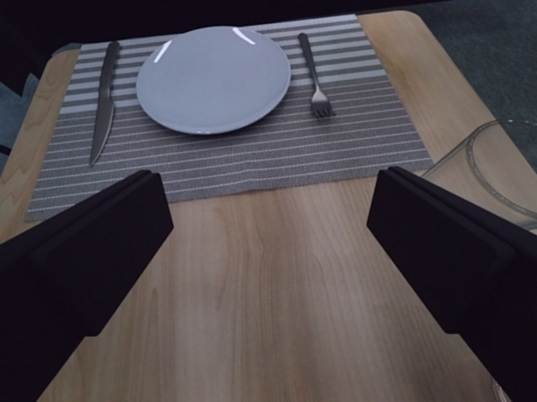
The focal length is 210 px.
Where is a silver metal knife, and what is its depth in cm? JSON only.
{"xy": [102, 130], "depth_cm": 26.6}
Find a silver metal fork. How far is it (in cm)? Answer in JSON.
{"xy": [319, 103], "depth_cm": 27.3}
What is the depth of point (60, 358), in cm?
3.9
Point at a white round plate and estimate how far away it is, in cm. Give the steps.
Pixel: (246, 68)
Opposite edges: (136, 93), (290, 67)
Apparent span = √((290 - 136)² + (93 - 67)²) = 156 px
Actual span ≈ 20.2 cm
Distance from the camera = focal length · actual span / apparent span = 210 · 20.2 / 156 = 27.2 cm
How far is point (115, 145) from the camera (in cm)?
26.1
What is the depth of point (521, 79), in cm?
110.7
